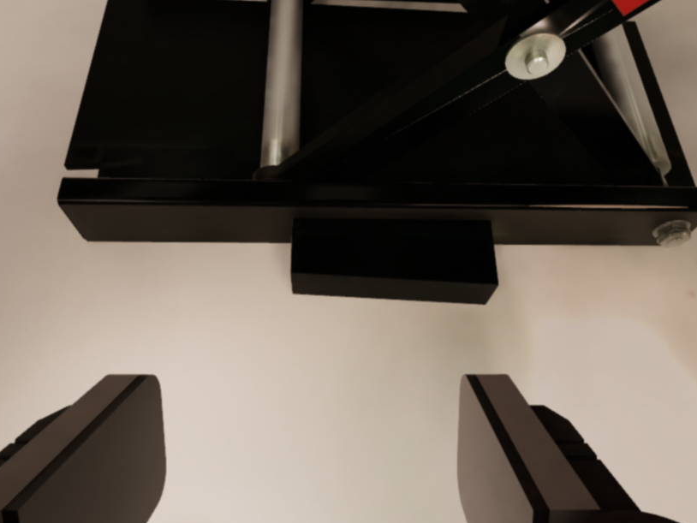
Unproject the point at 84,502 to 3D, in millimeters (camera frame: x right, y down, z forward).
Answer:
(-32, 29, 68)

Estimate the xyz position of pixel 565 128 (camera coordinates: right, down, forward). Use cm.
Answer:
(15.2, -9.3, 39.2)

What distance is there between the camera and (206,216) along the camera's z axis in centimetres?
31.6

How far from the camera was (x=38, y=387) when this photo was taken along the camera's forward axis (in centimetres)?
29.9

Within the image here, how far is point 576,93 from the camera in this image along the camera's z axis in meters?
0.287

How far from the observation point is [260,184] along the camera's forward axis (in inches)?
12.31

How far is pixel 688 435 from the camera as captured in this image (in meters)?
0.303

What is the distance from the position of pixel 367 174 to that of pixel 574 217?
123 mm

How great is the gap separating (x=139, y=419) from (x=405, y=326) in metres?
0.249

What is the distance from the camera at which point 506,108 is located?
39.8cm

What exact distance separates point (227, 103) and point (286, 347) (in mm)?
179

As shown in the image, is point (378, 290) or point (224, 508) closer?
point (224, 508)

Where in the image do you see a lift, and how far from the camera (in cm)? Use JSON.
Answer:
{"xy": [408, 103], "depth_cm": 27.2}

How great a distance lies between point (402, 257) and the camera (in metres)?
0.311

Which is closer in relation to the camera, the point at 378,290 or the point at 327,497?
the point at 327,497

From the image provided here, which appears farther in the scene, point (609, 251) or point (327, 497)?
point (609, 251)

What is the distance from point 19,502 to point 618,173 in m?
0.367

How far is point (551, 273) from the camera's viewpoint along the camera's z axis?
1.133ft
